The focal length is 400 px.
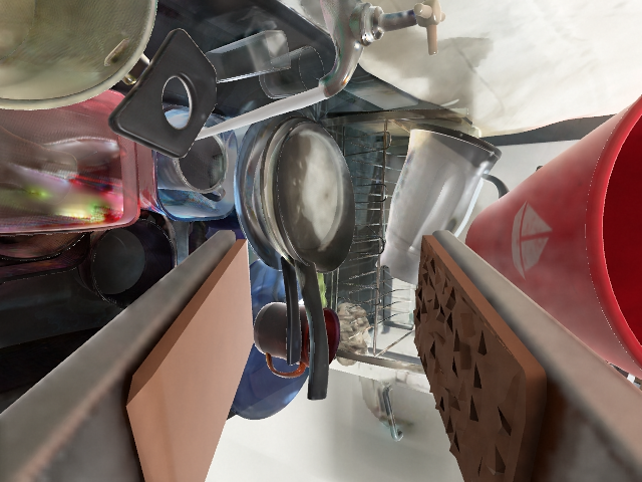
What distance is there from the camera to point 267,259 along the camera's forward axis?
1.774ft

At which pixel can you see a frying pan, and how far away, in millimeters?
(299, 172), 542 millimeters

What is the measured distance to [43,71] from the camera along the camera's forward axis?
245mm

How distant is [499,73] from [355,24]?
1.197ft

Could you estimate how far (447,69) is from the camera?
1.833 ft

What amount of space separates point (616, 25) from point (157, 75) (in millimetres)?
555

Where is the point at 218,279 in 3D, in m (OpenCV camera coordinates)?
(-0.016, 0.006, 0.063)

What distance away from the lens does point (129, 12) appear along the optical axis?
9.51 inches

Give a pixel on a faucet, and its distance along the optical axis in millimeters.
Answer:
(350,26), 304 millimeters

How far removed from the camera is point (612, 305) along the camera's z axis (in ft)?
0.309

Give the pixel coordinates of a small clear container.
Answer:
[263, 47]

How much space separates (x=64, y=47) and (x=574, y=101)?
27.14 inches

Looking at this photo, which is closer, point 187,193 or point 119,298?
point 119,298

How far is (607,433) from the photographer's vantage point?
3.1 cm

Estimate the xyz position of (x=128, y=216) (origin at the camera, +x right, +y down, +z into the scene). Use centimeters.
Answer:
(-20.4, -2.6, 42.9)

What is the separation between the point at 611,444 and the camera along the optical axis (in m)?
0.030

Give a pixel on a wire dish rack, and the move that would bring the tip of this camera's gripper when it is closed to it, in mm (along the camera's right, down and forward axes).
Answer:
(368, 117), offset (77, -217, 590)

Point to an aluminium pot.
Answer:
(86, 37)

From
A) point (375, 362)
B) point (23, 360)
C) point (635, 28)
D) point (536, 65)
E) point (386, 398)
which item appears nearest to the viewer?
point (23, 360)

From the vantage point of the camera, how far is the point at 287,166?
520 millimetres

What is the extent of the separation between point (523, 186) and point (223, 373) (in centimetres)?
14.3

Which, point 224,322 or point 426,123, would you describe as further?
point 426,123
